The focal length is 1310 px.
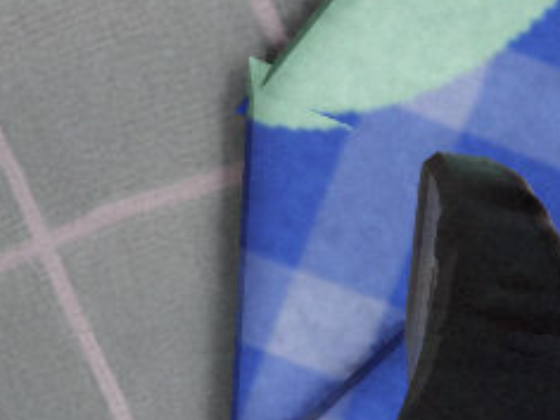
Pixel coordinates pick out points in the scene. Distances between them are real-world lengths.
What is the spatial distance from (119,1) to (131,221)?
0.04 metres

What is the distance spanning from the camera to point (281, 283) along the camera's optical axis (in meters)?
0.21

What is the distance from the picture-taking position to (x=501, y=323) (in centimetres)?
8.1

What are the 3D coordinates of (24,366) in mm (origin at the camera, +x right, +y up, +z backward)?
(-42, -26, -215)

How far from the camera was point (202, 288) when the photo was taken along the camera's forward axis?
21.2cm

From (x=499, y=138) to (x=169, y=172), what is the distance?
5.1 cm

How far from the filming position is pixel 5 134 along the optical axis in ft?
0.69

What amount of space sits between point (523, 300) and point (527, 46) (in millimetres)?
122

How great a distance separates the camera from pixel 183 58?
207 mm

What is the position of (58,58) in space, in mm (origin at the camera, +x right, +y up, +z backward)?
(-35, 24, -207)

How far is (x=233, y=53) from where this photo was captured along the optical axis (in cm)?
20.6

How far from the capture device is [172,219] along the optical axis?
0.691 ft

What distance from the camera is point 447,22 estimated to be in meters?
0.20

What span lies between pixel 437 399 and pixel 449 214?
30 millimetres

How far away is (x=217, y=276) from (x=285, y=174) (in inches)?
0.83

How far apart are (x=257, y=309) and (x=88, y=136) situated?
38 millimetres

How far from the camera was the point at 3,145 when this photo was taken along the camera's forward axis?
0.21 meters

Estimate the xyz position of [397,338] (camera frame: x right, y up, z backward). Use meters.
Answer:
(0.018, -0.020, -0.204)
